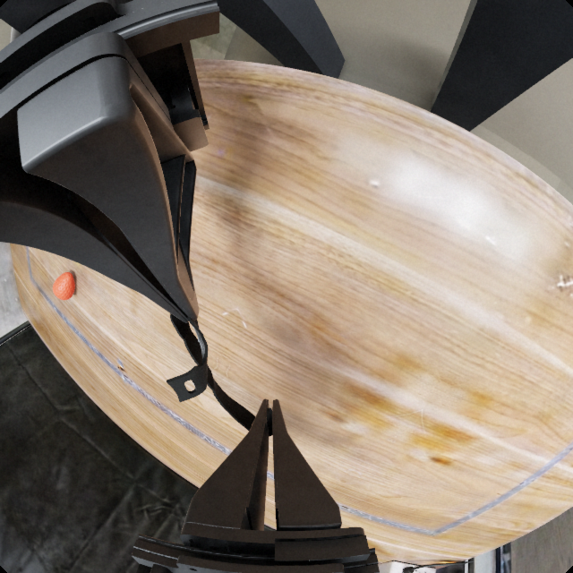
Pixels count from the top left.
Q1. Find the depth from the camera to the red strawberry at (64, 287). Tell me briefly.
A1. 34.9 centimeters.

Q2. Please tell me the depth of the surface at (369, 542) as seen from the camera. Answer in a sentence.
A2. It's roughly 35.0 centimeters from the lens.

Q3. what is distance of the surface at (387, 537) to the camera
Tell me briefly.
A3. 32.6 centimeters, roughly.

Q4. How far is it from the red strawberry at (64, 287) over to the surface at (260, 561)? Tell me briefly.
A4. Just about 46.9 centimeters.

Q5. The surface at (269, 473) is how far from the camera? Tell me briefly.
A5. 34.6 centimeters or so.

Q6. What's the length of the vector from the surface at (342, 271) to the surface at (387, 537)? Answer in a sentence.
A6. That's roughly 49.9 centimeters.

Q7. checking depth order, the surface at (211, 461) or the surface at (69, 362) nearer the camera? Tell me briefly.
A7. The surface at (211, 461), it seems.

